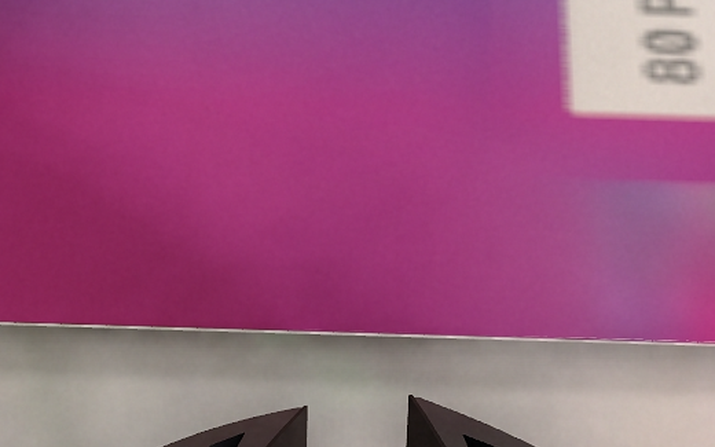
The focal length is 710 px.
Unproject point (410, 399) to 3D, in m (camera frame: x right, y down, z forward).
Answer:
(0.009, 0.029, 0.117)

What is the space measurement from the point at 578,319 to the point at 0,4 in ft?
0.47

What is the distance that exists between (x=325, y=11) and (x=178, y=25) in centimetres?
3.3

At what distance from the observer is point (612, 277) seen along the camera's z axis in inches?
5.77

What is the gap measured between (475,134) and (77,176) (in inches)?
3.38

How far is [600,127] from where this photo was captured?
15.4 centimetres

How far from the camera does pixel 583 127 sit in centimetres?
15.4

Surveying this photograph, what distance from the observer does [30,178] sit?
151 millimetres

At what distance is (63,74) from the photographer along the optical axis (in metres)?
0.16

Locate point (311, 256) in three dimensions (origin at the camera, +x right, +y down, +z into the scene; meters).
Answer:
(-0.010, 0.007, 0.147)

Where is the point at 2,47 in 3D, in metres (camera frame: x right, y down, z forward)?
(-0.079, -0.039, 0.157)

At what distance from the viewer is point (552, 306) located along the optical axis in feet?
0.48

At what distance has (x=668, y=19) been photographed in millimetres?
160

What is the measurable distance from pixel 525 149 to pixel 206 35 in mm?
75

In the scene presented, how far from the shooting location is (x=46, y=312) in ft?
0.47

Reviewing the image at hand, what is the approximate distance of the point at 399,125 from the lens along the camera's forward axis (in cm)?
15.4

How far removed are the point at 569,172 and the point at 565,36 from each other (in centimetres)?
3.2

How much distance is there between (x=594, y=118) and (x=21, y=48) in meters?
0.13
